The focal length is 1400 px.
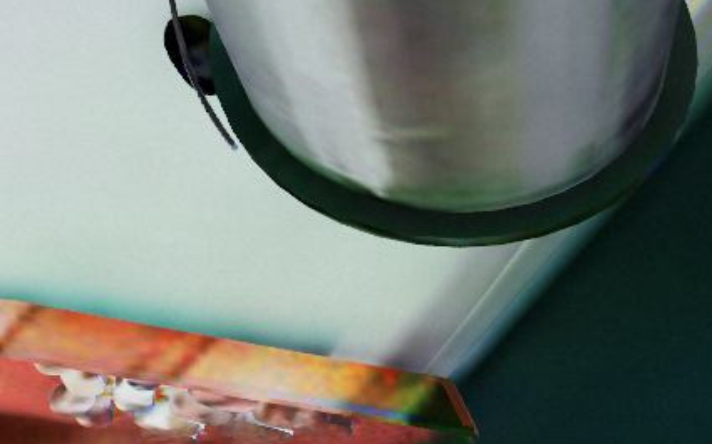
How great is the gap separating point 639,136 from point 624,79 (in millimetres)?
24

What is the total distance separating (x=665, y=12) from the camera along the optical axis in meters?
0.161

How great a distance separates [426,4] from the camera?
13.5 cm

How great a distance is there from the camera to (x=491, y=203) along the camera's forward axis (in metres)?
0.178

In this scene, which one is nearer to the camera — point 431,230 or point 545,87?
point 545,87

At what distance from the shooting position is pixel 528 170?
17.1 cm

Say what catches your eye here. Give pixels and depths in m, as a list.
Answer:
- spool (402, 0): 0.135 m

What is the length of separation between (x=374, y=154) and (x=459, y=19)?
34 millimetres

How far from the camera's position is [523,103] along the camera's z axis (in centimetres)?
15.5

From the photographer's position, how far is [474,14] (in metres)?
0.137

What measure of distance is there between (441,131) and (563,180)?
2.6 cm

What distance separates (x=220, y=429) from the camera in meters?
0.425

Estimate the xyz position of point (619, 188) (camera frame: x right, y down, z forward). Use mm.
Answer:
(34, -4, 181)

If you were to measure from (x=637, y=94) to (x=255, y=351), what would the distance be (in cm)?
23.0

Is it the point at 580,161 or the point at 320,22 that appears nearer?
the point at 320,22

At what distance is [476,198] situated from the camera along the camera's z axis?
0.176m

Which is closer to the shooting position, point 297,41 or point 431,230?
point 297,41

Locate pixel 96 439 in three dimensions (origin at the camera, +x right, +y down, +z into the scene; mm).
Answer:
(-80, 67, 438)
